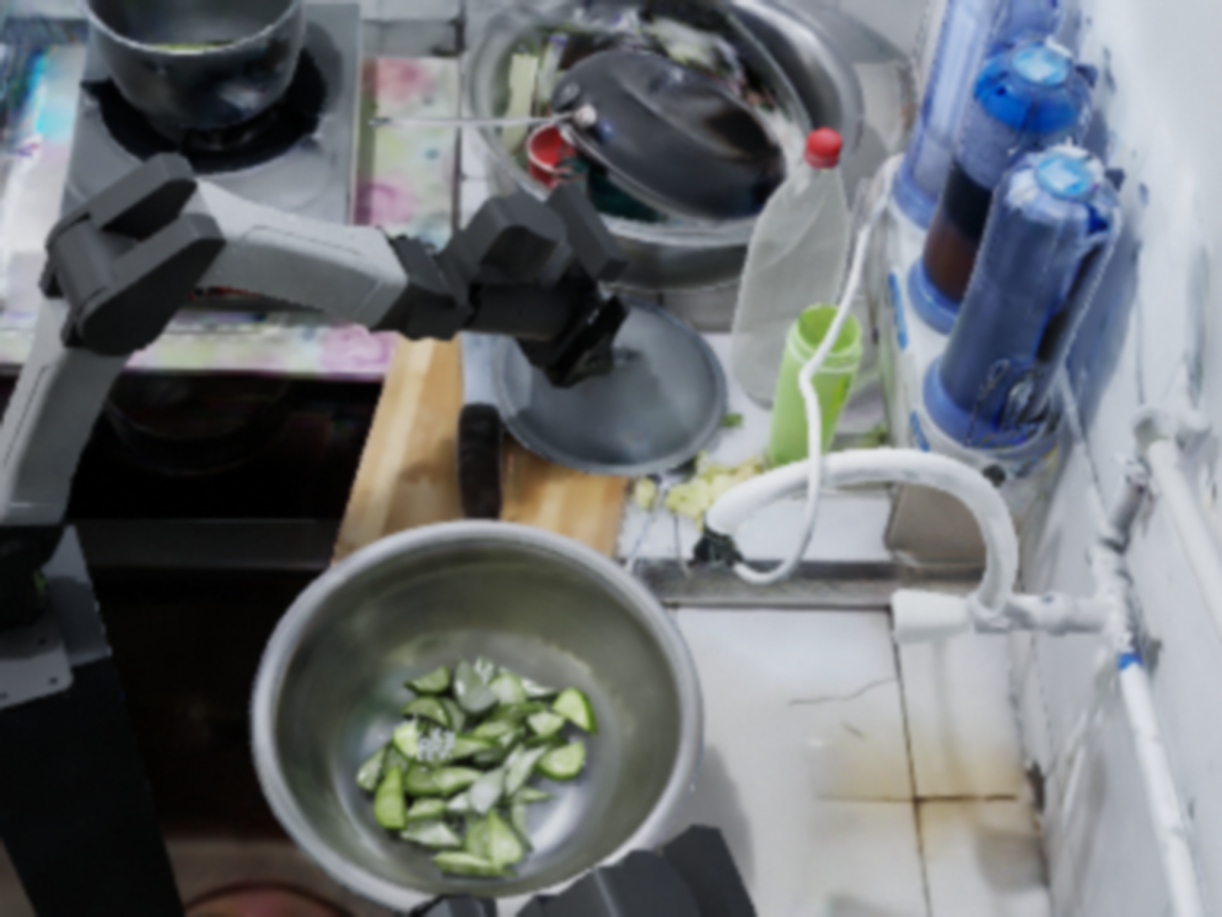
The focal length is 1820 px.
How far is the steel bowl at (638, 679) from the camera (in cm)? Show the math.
Real size ≈ 34.3 cm
Edge pixels: (274, 810), (671, 620)
Size in pixels = sqrt((671 - 274)^2 + (810 - 620)^2) = 440 px
Distance from the camera = focal length * real size / size in pixels = 1820 * 34.3 / 440 = 141.9 cm
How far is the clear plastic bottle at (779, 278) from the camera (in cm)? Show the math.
Real size ≈ 8.6 cm
Edge pixels: (744, 271), (839, 292)
Size in pixels = sqrt((839 - 744)^2 + (292 - 271)^2) = 97 px
Distance from the camera = focal length * real size / size in pixels = 1820 * 8.6 / 97 = 161.4 cm
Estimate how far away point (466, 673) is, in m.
1.50
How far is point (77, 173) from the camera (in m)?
1.72
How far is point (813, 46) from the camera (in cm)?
184.7
